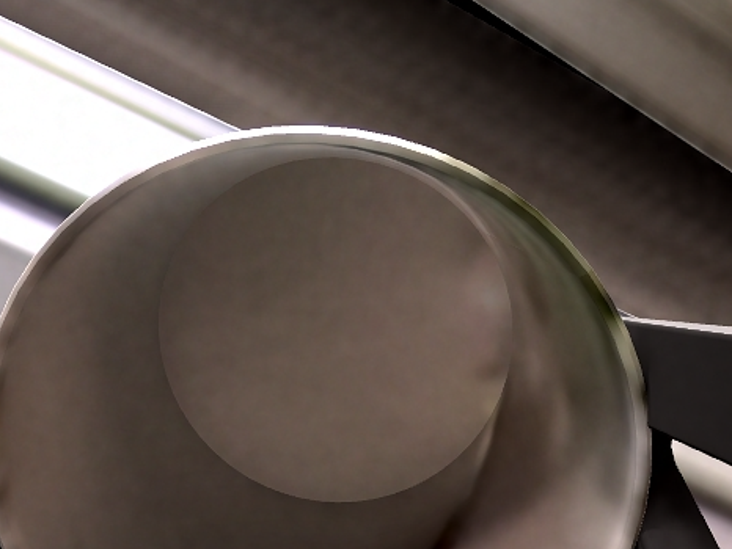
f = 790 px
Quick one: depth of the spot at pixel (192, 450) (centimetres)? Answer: It's 12.0 cm away.
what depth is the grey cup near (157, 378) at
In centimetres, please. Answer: The camera is 12.0 cm from the grey cup near (157, 378).
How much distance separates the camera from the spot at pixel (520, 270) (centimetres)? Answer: The spot at pixel (520, 270) sits about 10.3 cm away.
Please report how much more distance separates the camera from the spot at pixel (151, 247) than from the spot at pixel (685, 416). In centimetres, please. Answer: That's about 4.0 cm.
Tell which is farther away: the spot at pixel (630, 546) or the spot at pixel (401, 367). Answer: The spot at pixel (401, 367) is further away.
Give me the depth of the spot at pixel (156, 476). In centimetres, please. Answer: Its depth is about 10.7 cm.
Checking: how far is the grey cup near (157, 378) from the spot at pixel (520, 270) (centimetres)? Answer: Close to 5.7 cm.
